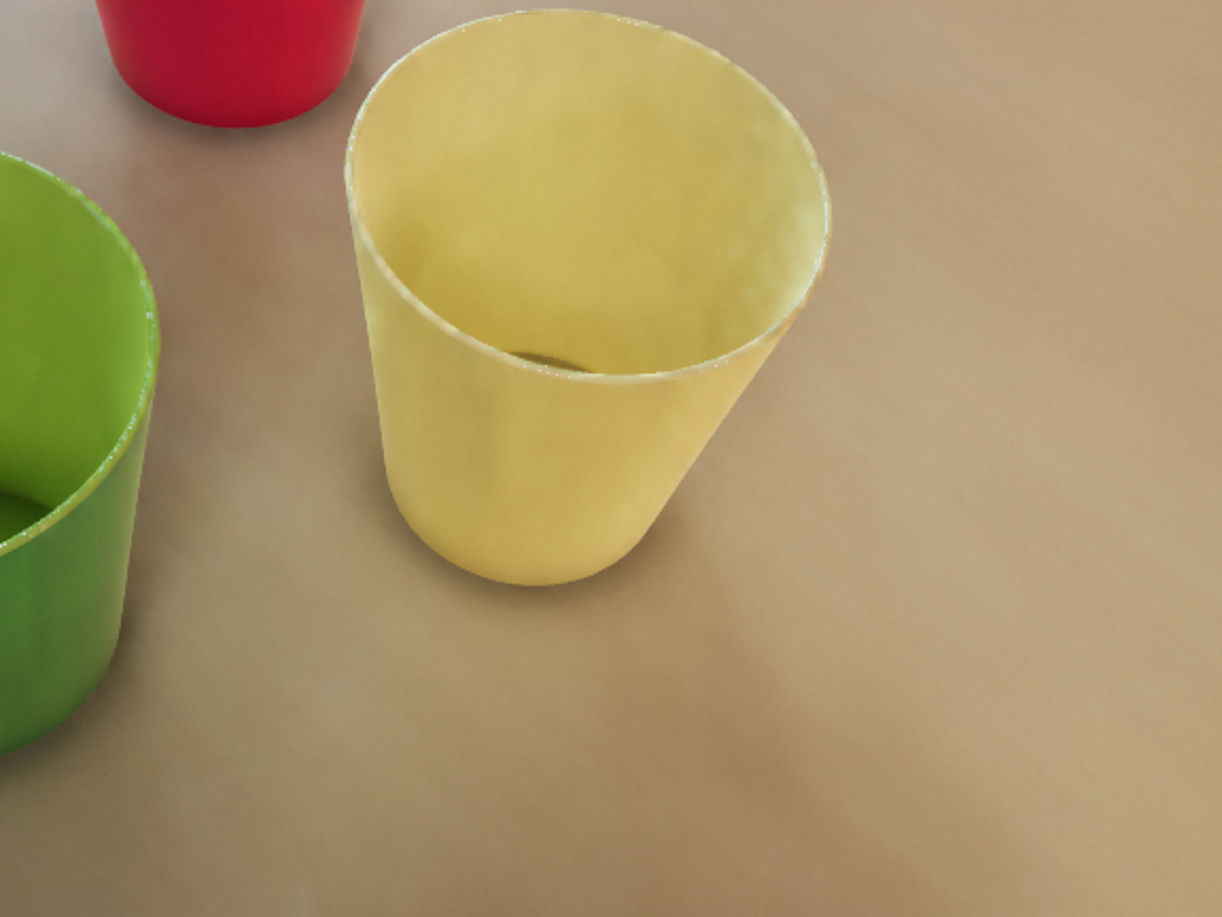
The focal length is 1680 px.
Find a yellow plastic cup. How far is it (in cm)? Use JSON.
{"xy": [673, 202], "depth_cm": 29.7}
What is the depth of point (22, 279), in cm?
26.0
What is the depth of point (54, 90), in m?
0.360
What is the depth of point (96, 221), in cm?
24.0
